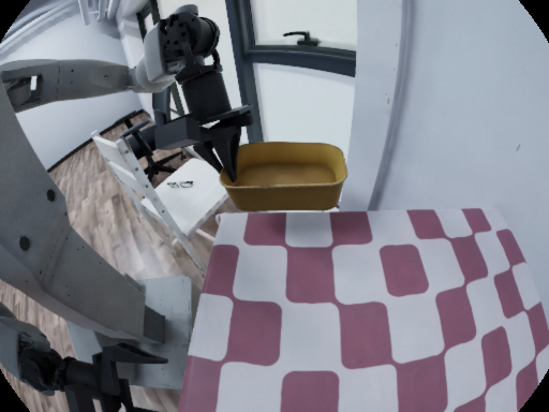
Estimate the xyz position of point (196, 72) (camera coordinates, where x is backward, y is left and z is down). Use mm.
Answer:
(-212, 90, -155)

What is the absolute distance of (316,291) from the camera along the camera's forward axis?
0.896 feet

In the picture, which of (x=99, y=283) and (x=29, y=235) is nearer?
(x=29, y=235)

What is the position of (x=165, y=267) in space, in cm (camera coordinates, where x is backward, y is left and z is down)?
(-118.9, 66.1, 37.5)

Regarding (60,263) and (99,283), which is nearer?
(60,263)

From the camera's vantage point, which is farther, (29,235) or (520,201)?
(520,201)

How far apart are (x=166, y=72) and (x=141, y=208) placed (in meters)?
0.874

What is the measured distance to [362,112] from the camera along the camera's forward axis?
491mm

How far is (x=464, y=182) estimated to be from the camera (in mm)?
389

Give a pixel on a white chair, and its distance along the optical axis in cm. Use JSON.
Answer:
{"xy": [159, 201], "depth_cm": 65.9}

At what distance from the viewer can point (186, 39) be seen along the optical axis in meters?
0.188

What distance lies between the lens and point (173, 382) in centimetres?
55.8

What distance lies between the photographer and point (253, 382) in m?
0.197

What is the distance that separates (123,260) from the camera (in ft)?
4.058

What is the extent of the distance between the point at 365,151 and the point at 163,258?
49.63 inches

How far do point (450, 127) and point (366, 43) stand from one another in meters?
0.265

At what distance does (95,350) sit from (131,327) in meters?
0.253

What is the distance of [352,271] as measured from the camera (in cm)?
28.6

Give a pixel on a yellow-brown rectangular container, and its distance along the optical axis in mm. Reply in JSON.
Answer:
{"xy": [264, 175], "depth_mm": 344}
